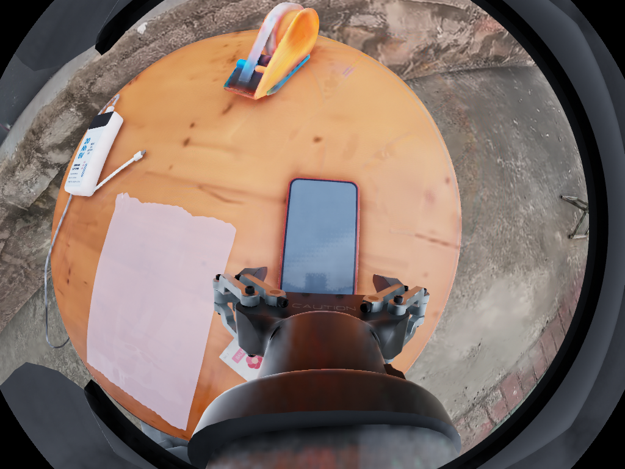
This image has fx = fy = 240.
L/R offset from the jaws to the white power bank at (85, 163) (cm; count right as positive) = -36.6
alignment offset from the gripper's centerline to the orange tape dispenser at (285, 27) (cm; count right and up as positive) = (-4.4, 30.6)
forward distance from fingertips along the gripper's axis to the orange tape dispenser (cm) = 3.8
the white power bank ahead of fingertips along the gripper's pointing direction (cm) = 2.2
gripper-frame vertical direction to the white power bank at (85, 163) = up
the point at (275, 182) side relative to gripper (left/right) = left
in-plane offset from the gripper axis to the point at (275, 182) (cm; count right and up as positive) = (-5.0, 8.9)
